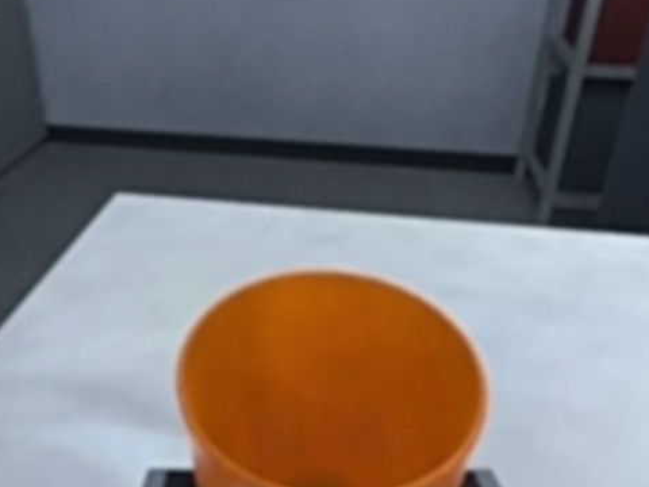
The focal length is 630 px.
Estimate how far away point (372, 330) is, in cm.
16.2
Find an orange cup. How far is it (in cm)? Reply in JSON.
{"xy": [377, 445], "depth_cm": 17.6}
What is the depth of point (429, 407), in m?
0.154
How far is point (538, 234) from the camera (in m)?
0.571
